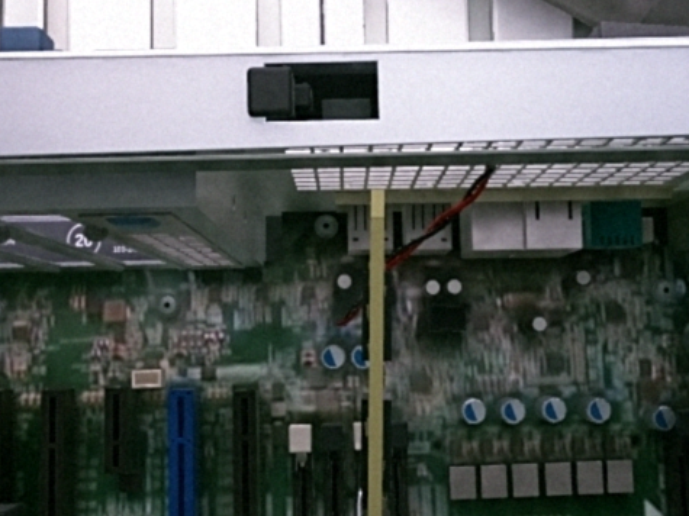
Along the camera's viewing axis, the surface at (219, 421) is twenty-eight centimetres out.
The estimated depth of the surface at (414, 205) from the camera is twenty-seven centimetres.
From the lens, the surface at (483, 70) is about fourteen centimetres away.
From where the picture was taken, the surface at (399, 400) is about twenty-eight centimetres away.
